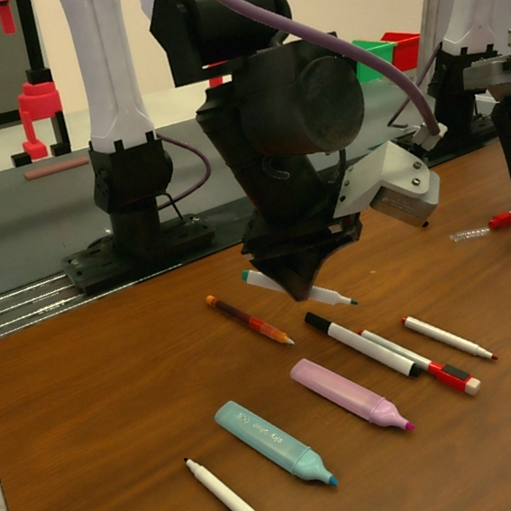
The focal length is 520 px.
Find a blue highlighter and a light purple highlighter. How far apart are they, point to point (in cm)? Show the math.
Blue highlighter: pixel (302, 458), depth ≈ 37.9 cm
Light purple highlighter: pixel (311, 372), depth ≈ 45.3 cm
Difference in the image plane ≈ 5.1 cm
Depth difference = 45.3 − 37.9 = 7.4 cm
Straight-line distance = √(difference in the image plane² + depth difference²) = √(5.1² + 7.4²) = 9.0 cm
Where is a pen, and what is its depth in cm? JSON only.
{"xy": [229, 309], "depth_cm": 55.8}
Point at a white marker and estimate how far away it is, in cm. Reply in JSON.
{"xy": [333, 299], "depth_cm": 48.5}
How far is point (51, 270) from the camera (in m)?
0.684
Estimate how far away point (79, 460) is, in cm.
41.9
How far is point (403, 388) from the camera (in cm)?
44.2
